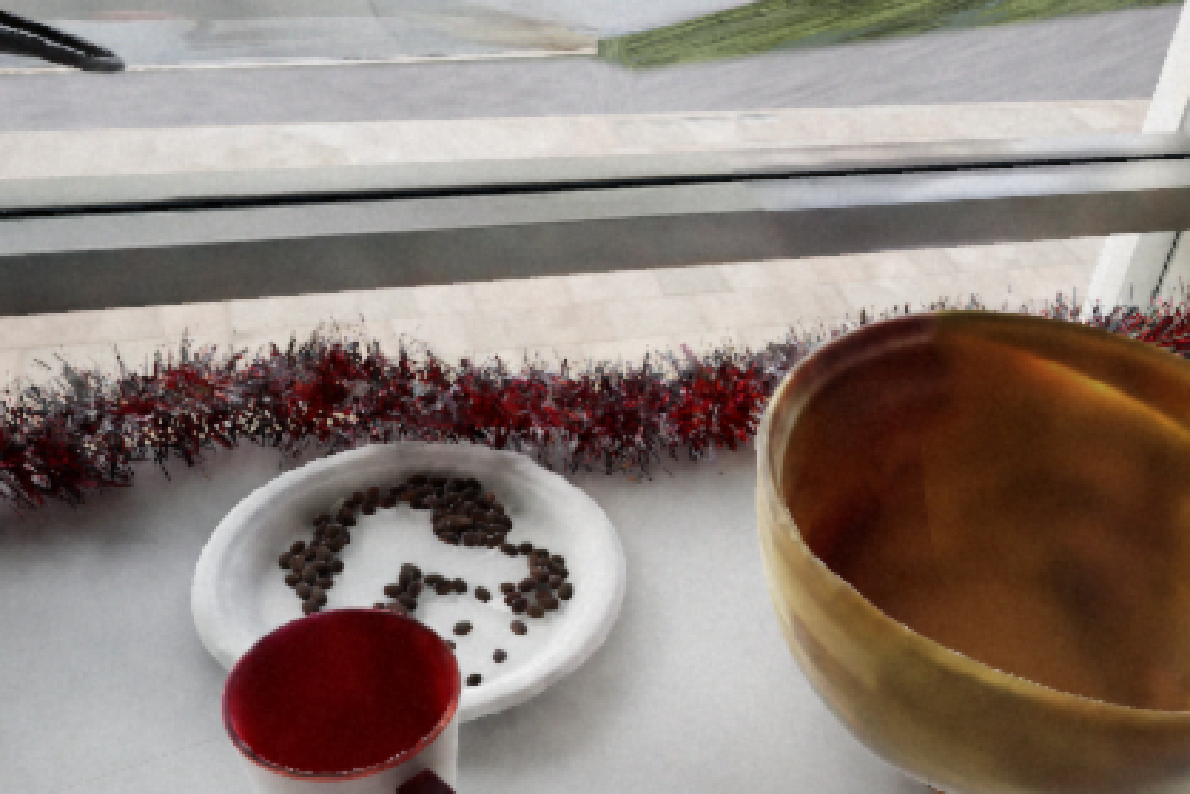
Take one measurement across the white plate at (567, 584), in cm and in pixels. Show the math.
Physical span ~ 22.3 cm
Edges: (216, 526), (617, 615)
Apparent span = sqrt((617 - 216)**2 + (615 - 526)**2) = 411 px
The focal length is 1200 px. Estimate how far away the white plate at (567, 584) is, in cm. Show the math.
Depth = focal length * physical span / apparent span = 1200 * 22.3 / 411 = 65.1 cm
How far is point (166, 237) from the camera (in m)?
0.79
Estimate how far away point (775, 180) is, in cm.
95.9
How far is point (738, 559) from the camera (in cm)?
71.2
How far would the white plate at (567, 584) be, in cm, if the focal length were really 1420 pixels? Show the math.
Depth = focal length * physical span / apparent span = 1420 * 22.3 / 411 = 77.0 cm
